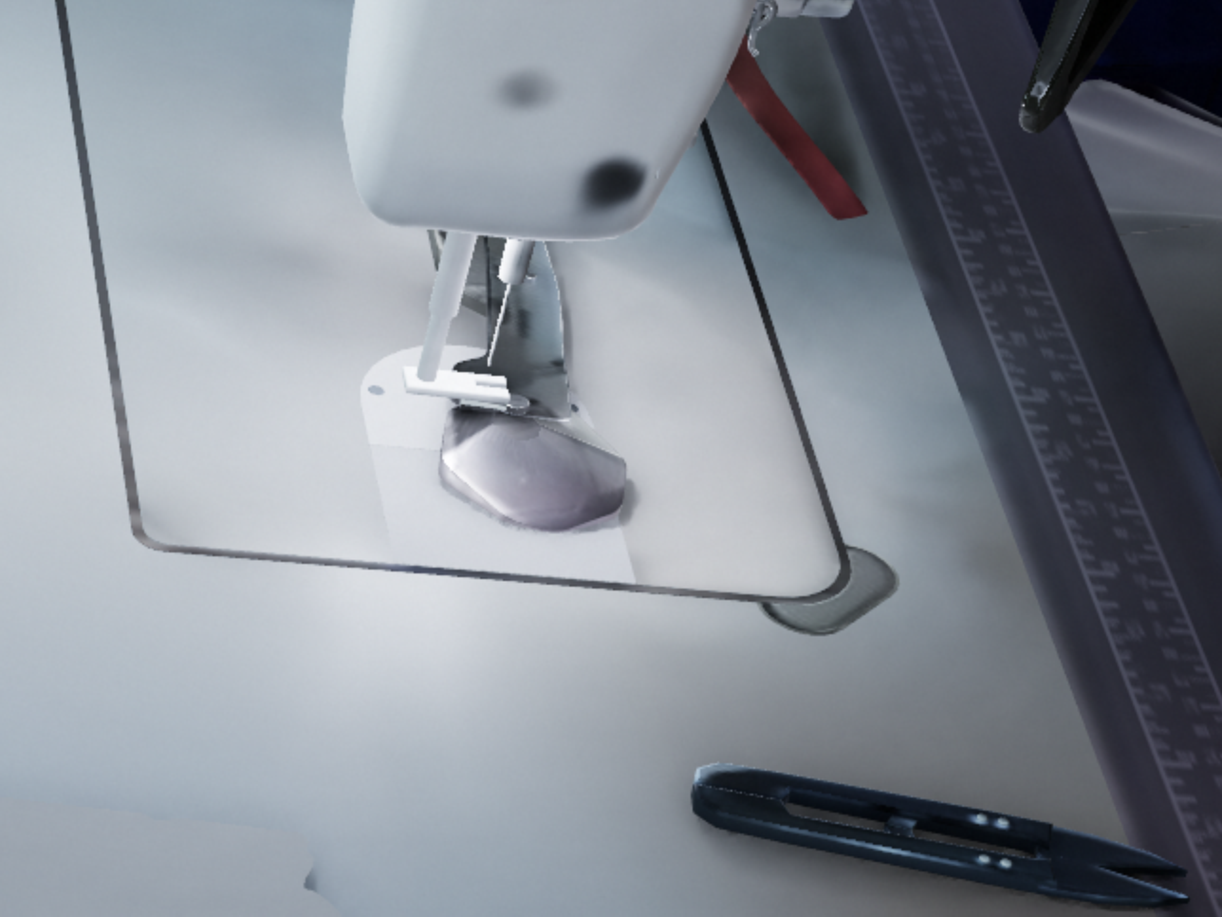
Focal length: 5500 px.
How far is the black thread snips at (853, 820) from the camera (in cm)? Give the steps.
Actual span ≈ 10.3 cm
Opposite edges: (693, 788), (1127, 875)
Span in pixels = sqrt((1127 - 693)^2 + (875 - 788)^2) = 443 px
Depth = focal length * actual span / span in pixels = 5500 * 10.3 / 443 = 127.9 cm
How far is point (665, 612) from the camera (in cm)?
132.0
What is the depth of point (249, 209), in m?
1.435
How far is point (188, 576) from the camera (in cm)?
129.2
